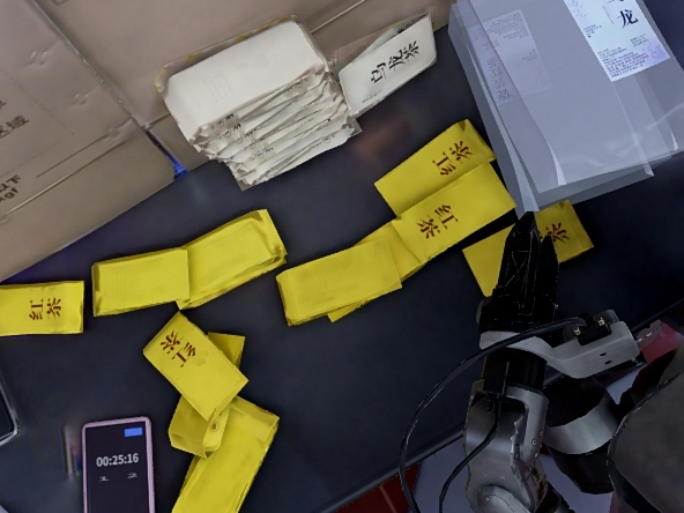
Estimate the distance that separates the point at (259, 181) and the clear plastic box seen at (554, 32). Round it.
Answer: 34 centimetres.
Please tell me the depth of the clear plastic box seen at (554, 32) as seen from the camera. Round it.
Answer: 71 centimetres.
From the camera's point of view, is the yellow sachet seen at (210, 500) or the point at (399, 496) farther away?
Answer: The point at (399, 496).
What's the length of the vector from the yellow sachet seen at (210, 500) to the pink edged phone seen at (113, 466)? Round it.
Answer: 12 centimetres.
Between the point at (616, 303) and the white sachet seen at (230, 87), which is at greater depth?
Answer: The point at (616, 303).
